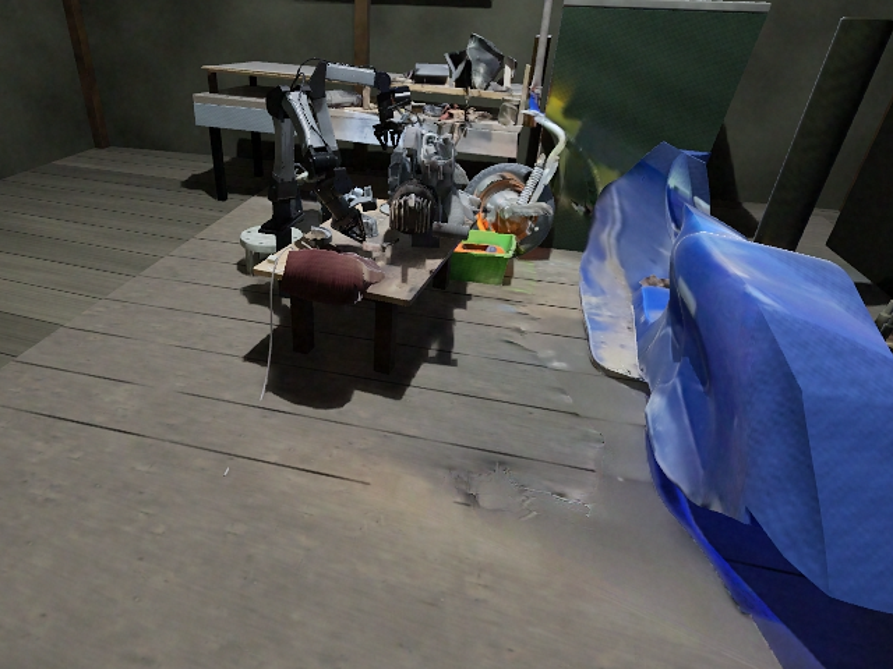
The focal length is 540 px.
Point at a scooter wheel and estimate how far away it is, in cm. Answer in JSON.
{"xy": [528, 216], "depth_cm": 222.3}
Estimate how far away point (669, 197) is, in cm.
191.4
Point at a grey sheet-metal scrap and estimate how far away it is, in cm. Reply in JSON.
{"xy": [477, 64], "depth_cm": 222.8}
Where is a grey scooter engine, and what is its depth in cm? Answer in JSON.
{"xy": [419, 202], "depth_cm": 144.2}
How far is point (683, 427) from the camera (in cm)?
118.3
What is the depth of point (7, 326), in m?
1.764
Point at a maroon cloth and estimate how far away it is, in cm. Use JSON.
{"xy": [313, 271], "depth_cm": 135.4}
